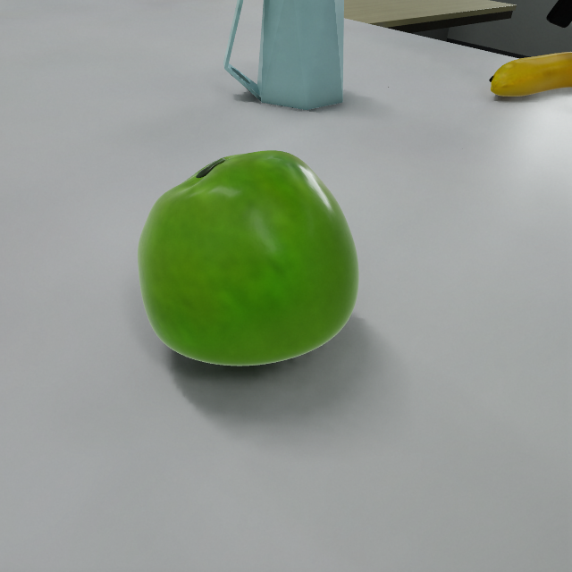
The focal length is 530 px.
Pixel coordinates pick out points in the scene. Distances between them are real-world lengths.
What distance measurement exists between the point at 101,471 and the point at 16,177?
0.239 m

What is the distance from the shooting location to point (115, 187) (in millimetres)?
332

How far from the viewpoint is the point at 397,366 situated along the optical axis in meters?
0.213

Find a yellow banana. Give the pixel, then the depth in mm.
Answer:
(546, 71), 513 mm

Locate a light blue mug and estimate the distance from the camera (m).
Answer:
[305,81], 0.453 m

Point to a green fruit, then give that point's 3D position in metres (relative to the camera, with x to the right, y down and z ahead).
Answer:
(267, 258), at (-0.006, -0.008, 0.163)

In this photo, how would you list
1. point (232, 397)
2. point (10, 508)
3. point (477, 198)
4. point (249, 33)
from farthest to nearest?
point (249, 33) > point (477, 198) > point (232, 397) > point (10, 508)

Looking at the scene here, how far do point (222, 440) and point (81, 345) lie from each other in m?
0.076

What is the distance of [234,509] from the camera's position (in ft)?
0.526

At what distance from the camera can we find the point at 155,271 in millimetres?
171

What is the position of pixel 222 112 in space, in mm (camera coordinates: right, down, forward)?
(-54, -149, 455)

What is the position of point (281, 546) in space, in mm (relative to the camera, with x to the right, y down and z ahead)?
(-1, 74, 152)

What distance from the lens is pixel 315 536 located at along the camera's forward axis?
155 millimetres

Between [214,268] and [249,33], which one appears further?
[249,33]

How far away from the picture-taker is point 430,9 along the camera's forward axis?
133.9 centimetres

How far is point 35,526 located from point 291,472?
0.253 feet

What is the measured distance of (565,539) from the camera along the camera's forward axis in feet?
0.515

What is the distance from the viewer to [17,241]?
276 millimetres

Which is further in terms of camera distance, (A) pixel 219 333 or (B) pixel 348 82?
(B) pixel 348 82

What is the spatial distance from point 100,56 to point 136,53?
41 millimetres
